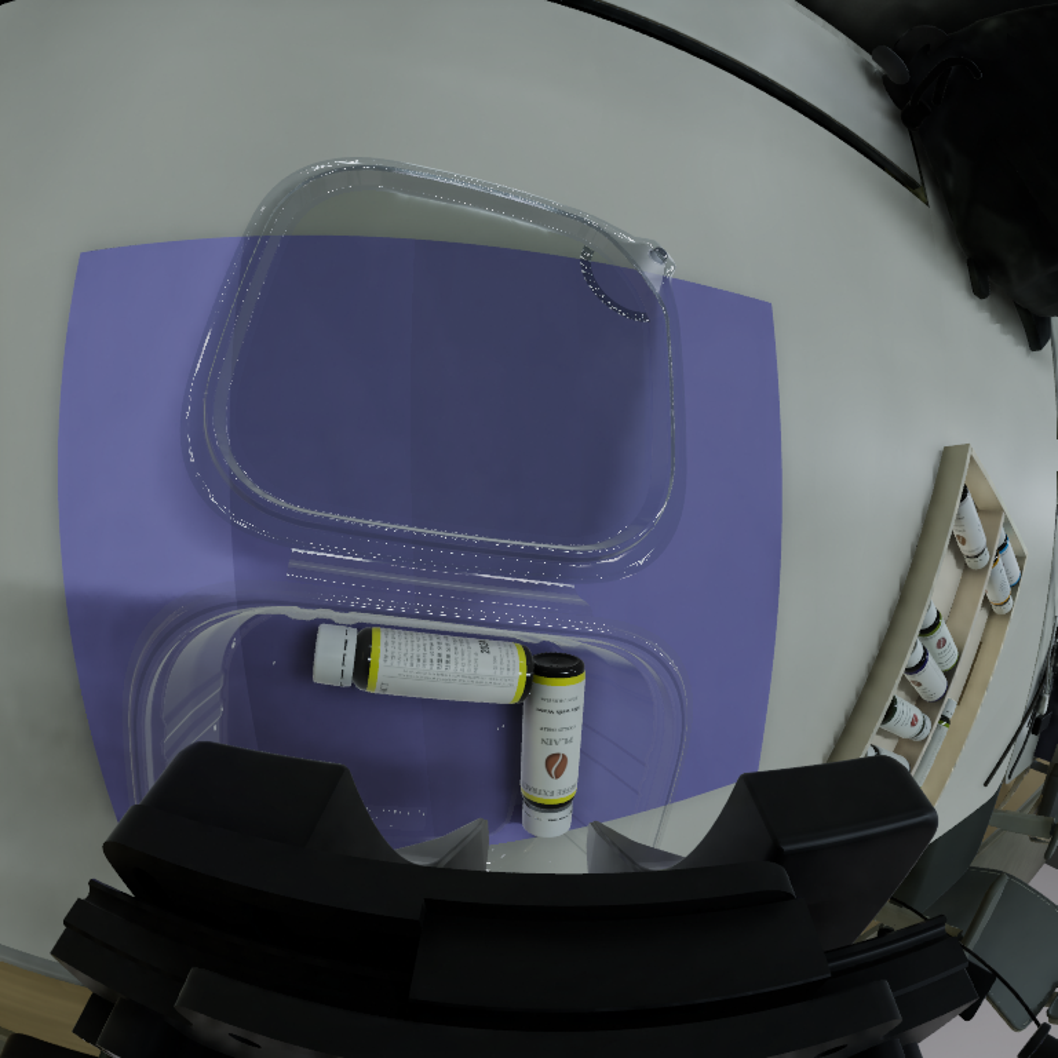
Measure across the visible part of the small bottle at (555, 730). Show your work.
Physical span ~ 2.3 cm
Edges: (522, 728), (581, 733)
Span in the image = sqrt((581 - 522)**2 + (733 - 728)**2) = 59 px
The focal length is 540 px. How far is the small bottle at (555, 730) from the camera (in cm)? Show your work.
Distance = focal length * physical span / span in the image = 540 * 2.3 / 59 = 21.1 cm
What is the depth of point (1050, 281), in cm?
30.0
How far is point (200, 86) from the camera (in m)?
0.150
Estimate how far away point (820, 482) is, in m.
0.266
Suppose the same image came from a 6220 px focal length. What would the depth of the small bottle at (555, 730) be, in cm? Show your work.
Distance = focal length * physical span / span in the image = 6220 * 2.3 / 59 = 242.5 cm
